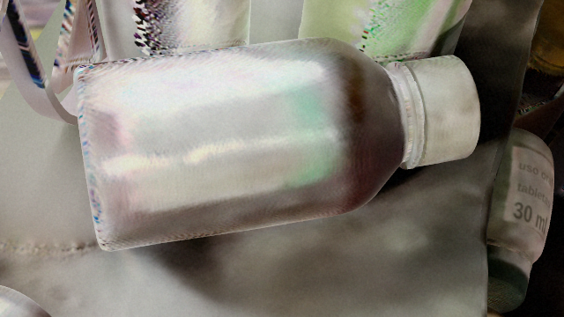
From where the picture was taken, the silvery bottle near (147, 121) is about 224 millimeters away.
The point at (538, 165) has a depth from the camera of 467 millimeters.
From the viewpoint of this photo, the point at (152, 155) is 223 millimeters away.
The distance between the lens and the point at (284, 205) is 237 millimeters.
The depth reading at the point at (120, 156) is 222 millimeters.
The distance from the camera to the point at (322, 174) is 234 millimeters.
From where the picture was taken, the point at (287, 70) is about 234 millimeters away.
